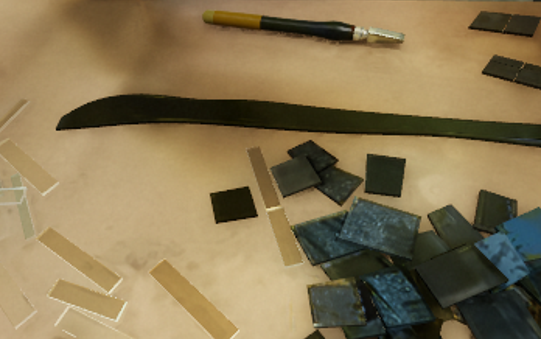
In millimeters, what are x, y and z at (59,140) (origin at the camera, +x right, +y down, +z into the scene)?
(-155, -21, 293)

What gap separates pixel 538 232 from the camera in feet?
0.77

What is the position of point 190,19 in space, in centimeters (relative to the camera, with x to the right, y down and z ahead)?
(-7.7, -14.3, 39.6)

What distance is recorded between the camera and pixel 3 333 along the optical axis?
0.20 metres

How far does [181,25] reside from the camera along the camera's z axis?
390 millimetres

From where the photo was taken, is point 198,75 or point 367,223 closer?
point 367,223

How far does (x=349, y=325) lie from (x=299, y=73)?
203mm

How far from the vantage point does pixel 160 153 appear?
0.28 metres

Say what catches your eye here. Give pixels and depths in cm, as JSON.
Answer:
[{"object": "long dark strip", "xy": [210, 111], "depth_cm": 30.5}]

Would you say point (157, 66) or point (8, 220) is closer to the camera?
point (8, 220)

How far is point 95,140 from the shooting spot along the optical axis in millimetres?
292

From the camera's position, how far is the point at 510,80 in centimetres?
31.9

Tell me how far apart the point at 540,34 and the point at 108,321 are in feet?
1.24

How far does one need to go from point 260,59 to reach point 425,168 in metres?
0.16

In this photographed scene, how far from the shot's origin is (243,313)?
0.21m

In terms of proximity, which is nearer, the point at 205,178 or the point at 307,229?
the point at 307,229

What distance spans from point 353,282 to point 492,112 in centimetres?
16.9

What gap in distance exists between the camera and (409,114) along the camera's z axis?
0.30 meters
